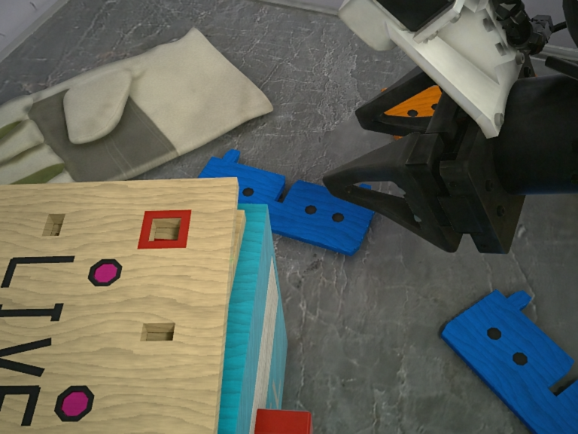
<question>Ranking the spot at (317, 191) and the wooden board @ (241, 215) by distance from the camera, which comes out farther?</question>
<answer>spot at (317, 191)</answer>
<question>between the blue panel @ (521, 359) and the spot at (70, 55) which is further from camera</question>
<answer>spot at (70, 55)</answer>
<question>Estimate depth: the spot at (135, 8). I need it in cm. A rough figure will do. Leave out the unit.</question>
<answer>64</answer>
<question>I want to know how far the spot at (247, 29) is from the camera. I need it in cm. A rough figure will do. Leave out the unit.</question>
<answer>60</answer>
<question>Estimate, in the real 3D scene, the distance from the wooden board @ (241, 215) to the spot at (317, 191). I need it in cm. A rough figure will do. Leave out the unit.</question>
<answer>19</answer>
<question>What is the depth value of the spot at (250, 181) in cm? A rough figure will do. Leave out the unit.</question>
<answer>47</answer>
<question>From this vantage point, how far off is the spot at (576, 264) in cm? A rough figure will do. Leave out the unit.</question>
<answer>42</answer>
